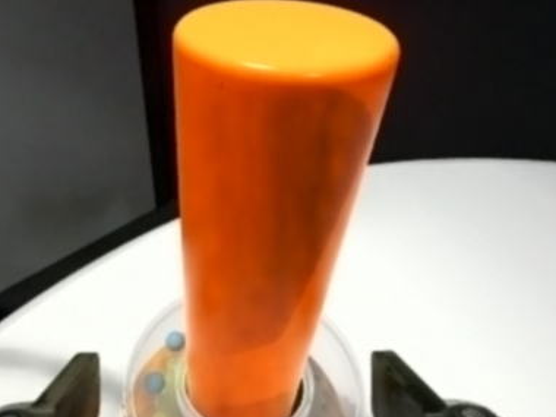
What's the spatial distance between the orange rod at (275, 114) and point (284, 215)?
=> 2.0 cm
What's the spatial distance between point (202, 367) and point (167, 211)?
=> 194.3 cm
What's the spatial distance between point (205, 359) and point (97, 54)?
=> 155.4 cm
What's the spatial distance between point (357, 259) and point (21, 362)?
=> 21.7 cm
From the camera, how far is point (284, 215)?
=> Close to 7.9 cm.
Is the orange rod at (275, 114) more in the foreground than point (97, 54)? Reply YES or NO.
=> YES
